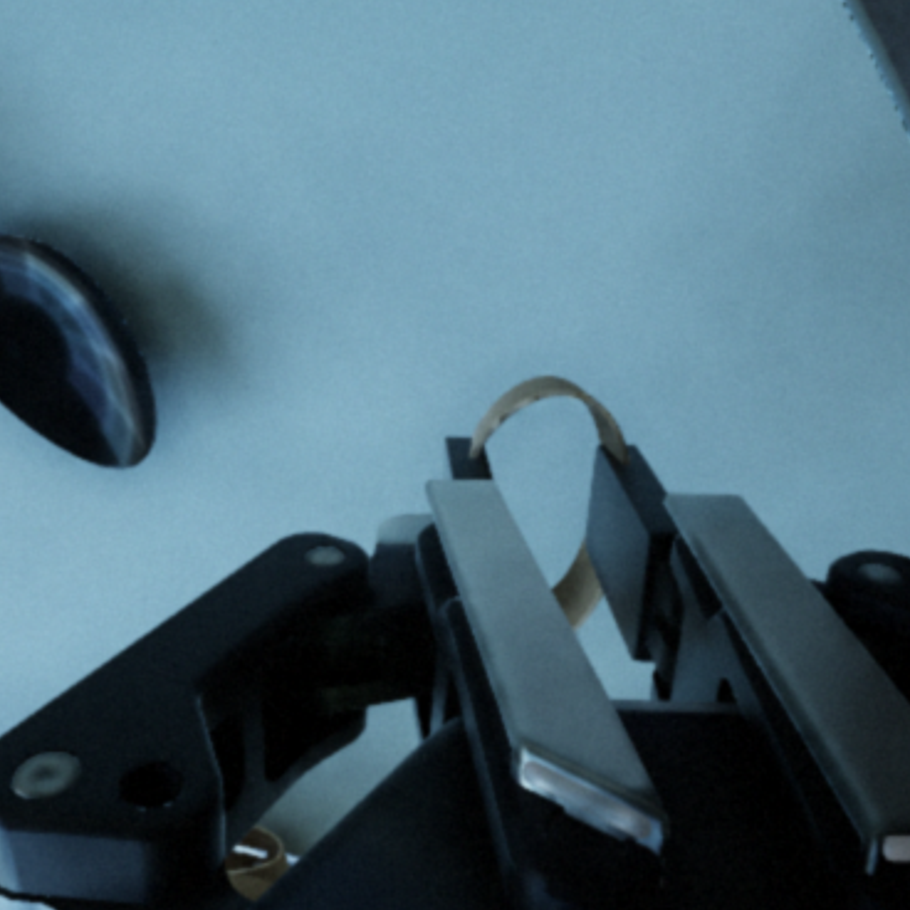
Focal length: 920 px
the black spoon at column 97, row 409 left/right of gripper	left
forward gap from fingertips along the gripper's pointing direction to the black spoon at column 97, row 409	3 centimeters
